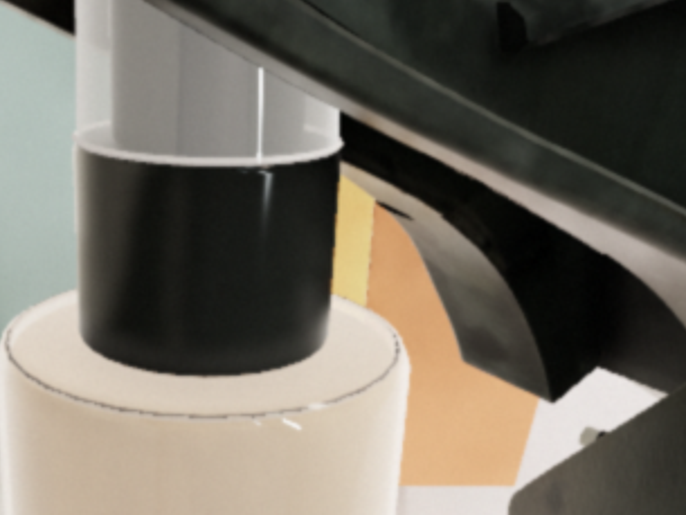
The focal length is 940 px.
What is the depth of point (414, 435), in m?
0.40
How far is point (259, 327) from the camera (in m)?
0.07
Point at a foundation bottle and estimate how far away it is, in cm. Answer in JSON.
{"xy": [280, 464], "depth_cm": 7.1}
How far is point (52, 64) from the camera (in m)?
0.29
